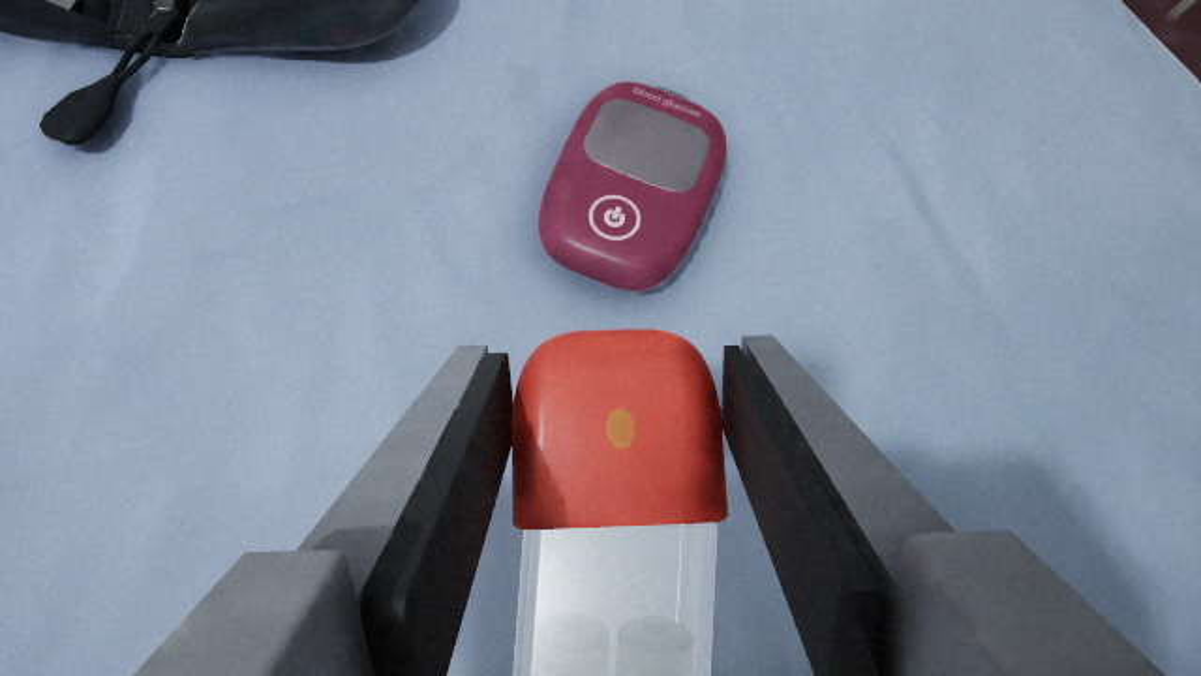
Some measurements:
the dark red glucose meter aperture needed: 5.4 cm.
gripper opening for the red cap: 2.7 cm.
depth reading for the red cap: 7.5 cm.
